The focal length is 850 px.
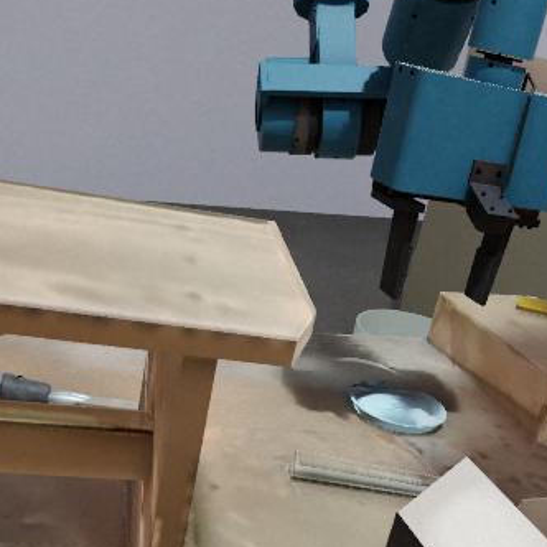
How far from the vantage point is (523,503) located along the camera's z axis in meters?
0.411

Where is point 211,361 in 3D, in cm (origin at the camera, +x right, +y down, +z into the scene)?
(-2.6, 3.8, 36.5)

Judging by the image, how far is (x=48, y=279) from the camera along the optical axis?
0.356 meters

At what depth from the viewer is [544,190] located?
638mm

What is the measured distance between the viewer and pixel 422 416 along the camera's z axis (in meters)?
0.733

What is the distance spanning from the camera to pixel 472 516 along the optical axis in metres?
0.347

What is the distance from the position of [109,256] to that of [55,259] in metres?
0.027

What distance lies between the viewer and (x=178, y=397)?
1.208ft

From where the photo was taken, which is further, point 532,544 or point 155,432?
point 155,432

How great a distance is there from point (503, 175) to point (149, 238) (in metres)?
0.300

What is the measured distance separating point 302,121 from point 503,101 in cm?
24.0

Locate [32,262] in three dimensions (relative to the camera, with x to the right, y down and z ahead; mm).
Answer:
(-103, -4, 371)

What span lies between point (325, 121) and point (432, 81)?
228 mm

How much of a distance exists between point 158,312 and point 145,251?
0.257ft

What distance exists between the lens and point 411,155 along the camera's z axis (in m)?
0.589

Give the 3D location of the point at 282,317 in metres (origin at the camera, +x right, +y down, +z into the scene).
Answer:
(0.004, 0.019, 0.367)

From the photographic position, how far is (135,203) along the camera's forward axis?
0.498 m

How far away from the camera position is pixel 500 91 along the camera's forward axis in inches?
23.44

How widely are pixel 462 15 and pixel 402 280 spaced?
215 mm
